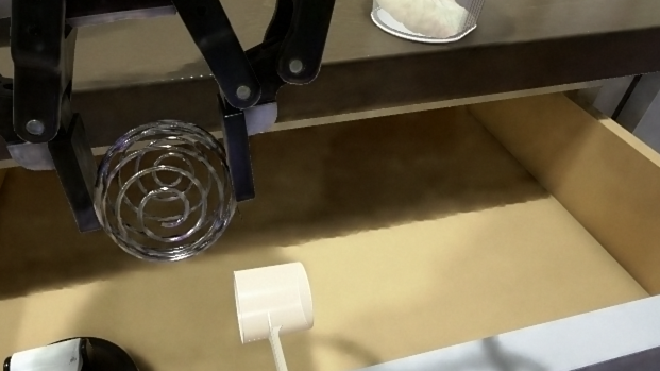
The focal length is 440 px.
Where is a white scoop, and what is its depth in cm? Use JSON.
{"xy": [287, 309], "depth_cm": 28.3}
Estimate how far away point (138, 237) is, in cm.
37.4
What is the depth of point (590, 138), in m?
0.367
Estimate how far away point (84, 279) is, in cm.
34.2
